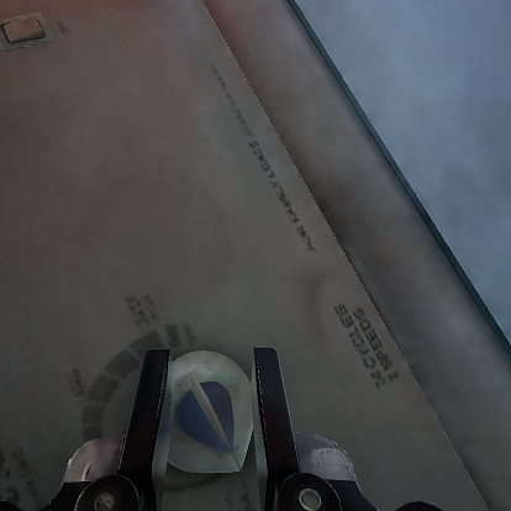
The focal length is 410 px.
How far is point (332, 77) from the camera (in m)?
0.186
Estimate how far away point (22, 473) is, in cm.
12.8
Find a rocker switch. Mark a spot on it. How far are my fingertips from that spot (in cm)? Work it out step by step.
Where the fingertips would meet: pixel (211, 371), depth ≈ 12.2 cm
Rocker switch: pixel (16, 31), depth ≈ 16.9 cm
Ahead = object depth - fingertip depth = 16.9 - 12.2 = 4.7 cm
Right of the fingertips ≈ -8.1 cm
Down from the fingertips ≈ -12.3 cm
Straight-line distance = √(ahead² + right² + down²) = √(4.7² + (-8.1)² + (-12.3)²) = 15.5 cm
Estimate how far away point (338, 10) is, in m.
0.172
